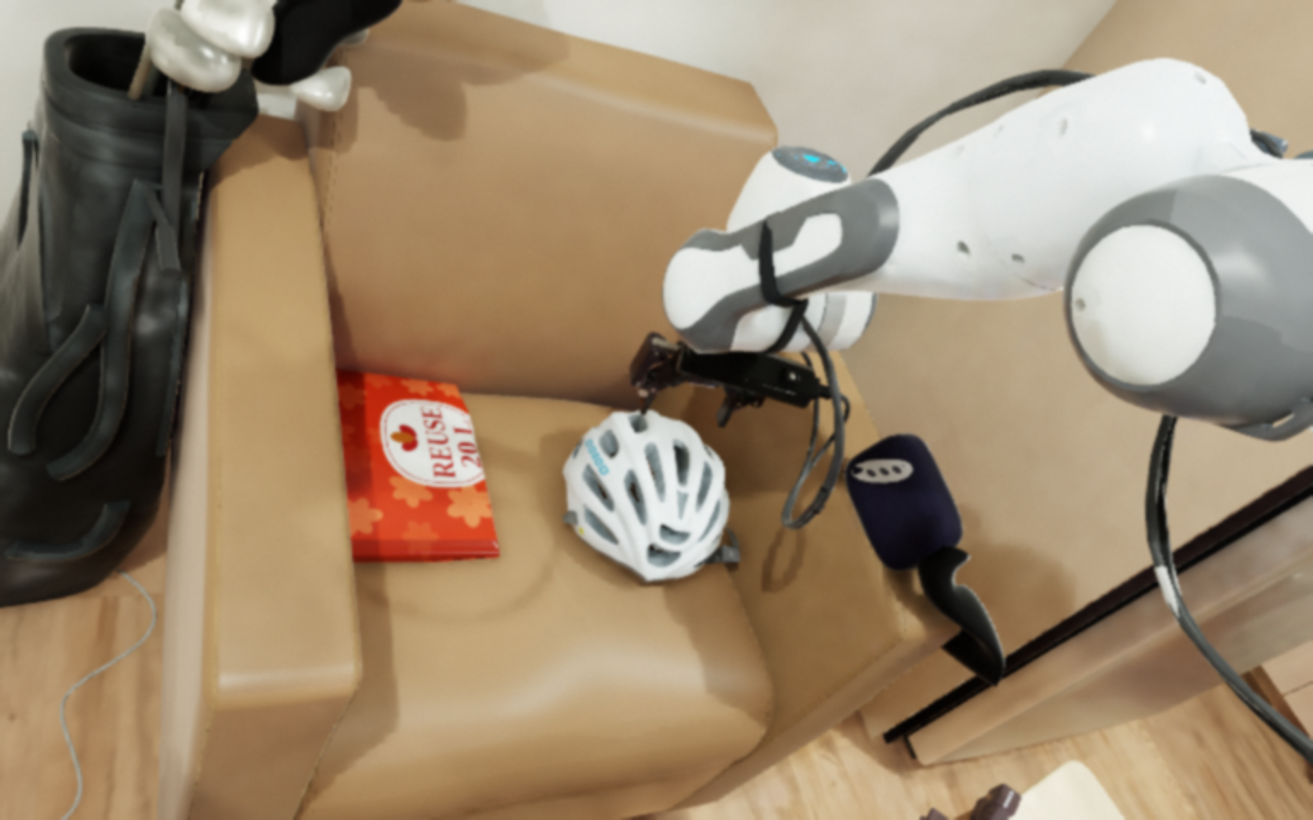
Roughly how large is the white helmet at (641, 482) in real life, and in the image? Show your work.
Actual span ≈ 21.6 cm
Edges: (628, 413), (660, 580)
Apparent span = √((660 − 628)² + (580 − 413)²) = 170 px
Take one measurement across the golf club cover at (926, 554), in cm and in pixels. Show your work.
Actual span ≈ 30.2 cm
Edges: (875, 442), (983, 679)
Apparent span = √((983 − 875)² + (679 − 442)²) = 260 px
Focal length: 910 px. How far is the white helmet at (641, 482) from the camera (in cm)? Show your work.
Distance from the camera = focal length × actual span ÷ apparent span = 910 × 21.6 ÷ 170 = 115.6 cm
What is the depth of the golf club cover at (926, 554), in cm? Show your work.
Distance from the camera = focal length × actual span ÷ apparent span = 910 × 30.2 ÷ 260 = 105.7 cm
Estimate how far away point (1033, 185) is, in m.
0.483
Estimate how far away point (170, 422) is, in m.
1.064
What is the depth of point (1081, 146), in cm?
45.9
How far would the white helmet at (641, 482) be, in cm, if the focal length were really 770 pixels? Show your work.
Distance from the camera = focal length × actual span ÷ apparent span = 770 × 21.6 ÷ 170 = 97.8 cm
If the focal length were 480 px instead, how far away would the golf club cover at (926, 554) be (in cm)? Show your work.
Distance from the camera = focal length × actual span ÷ apparent span = 480 × 30.2 ÷ 260 = 55.8 cm
